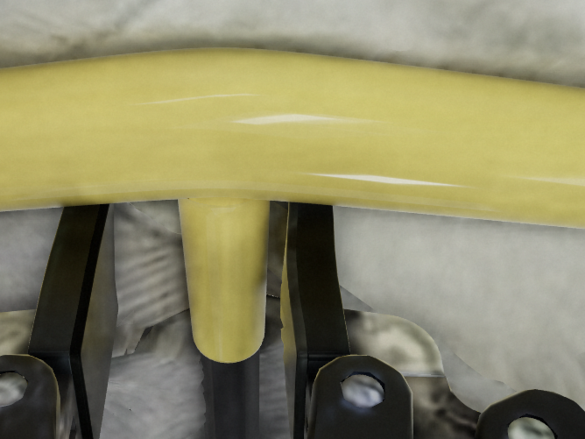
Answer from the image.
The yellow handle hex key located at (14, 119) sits 11.5 cm from the camera.
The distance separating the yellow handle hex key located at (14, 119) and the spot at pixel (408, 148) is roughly 5.3 cm.
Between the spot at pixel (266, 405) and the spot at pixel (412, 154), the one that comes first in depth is the spot at pixel (412, 154).
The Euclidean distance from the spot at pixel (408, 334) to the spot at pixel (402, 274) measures 2.3 cm.
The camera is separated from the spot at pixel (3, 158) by 11.6 cm.
